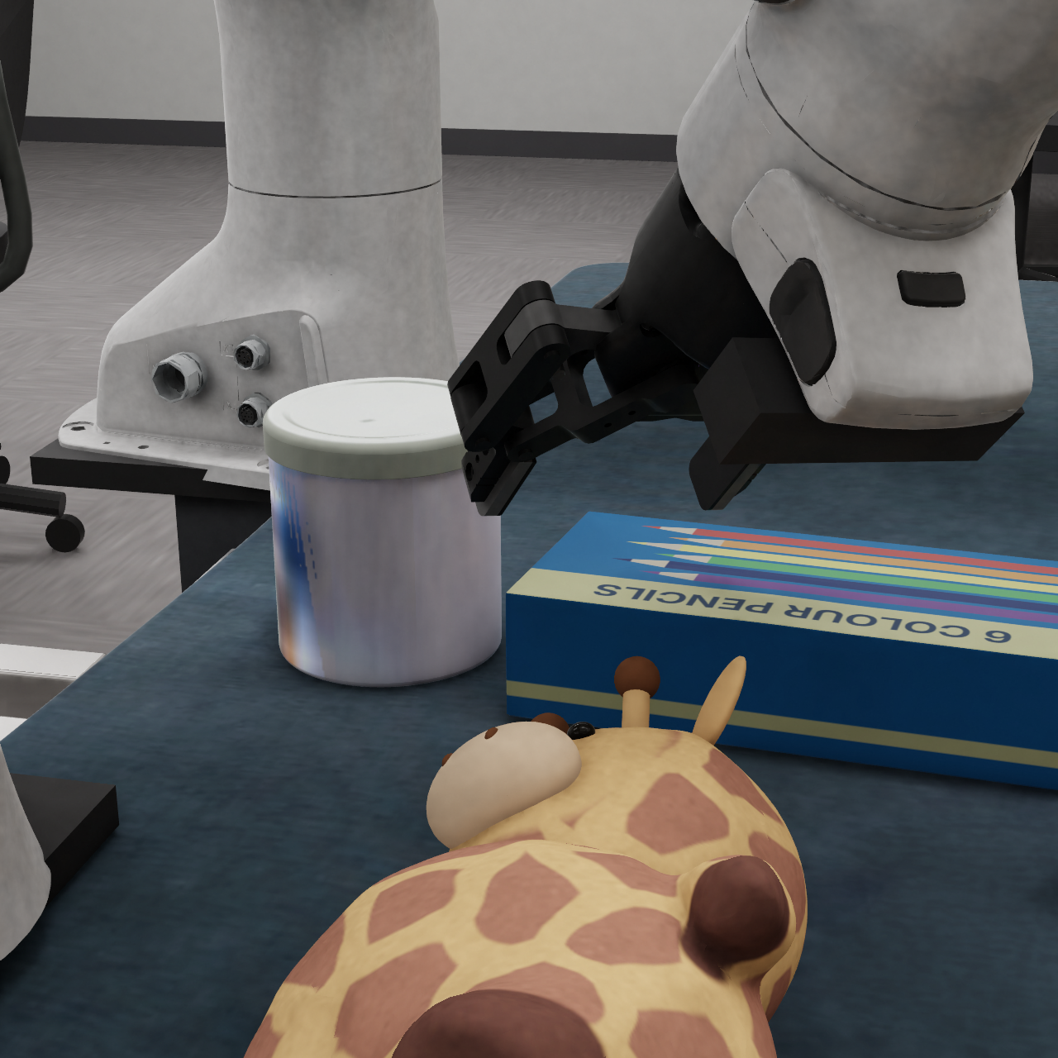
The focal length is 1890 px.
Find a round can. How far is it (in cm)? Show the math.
Position in the image: (373, 605)
Opposite edges: (275, 571), (500, 571)
Apparent span = 500 - 275 = 225 px
Physical span ~ 9.0 cm
Depth = focal length * physical span / apparent span = 1890 * 9.0 / 225 = 75.6 cm
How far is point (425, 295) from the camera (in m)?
0.967
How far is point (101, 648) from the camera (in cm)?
261.1
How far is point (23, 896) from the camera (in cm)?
55.8
